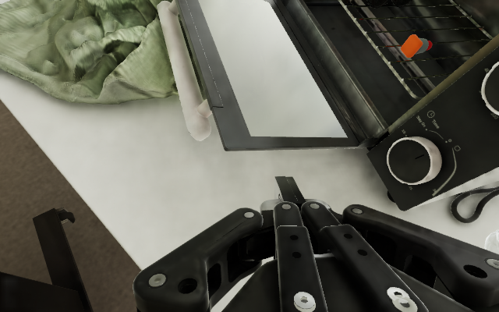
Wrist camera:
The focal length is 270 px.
1. Still short of the spot at pixel x=71, y=122 after the jaws advance 20 cm straight ahead?
nope
2. How far apart are the jaw tips and the power cord (cm)? Round it.
27 cm
3. How far past the fingertips, in the pointing direction, is the oven wire rack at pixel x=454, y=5 (cm)? Round it.
24 cm
4. which direction should the robot hand go, and how much, to face the oven wire rack straight on
I need it in cm. Round it.
right 27 cm, up 16 cm
5. From the tips of the fingers, how far forward along the approach axis is the spot at pixel x=66, y=111 (cm)? Round it.
12 cm
